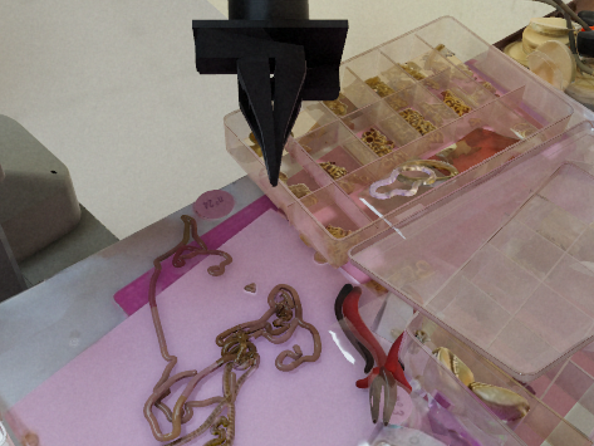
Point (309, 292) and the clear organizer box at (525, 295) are 17 cm apart.
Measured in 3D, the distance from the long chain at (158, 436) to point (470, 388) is 22 cm.
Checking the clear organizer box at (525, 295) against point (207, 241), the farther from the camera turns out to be point (207, 241).
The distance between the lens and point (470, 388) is 52 cm.
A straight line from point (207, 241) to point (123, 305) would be 9 cm long.
